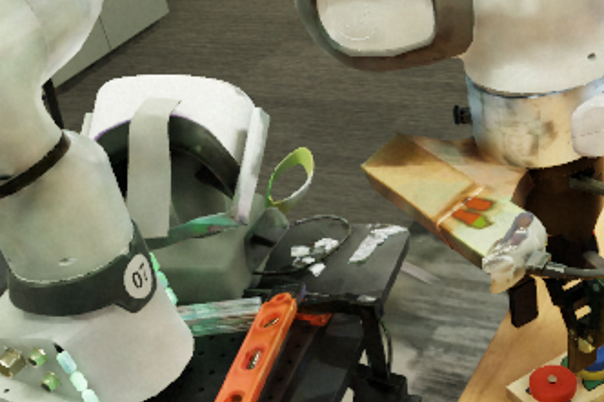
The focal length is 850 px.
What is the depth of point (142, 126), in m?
0.828
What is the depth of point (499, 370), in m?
0.706
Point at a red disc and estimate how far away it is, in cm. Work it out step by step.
Position in the image: (566, 382)
Endpoints: (529, 385), (576, 385)
Span in the image = 576 − 529 = 47 px
Real span ≈ 3.5 cm
Depth = focal length × real span ÷ span in the image = 850 × 3.5 ÷ 47 = 63.3 cm
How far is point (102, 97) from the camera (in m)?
0.894
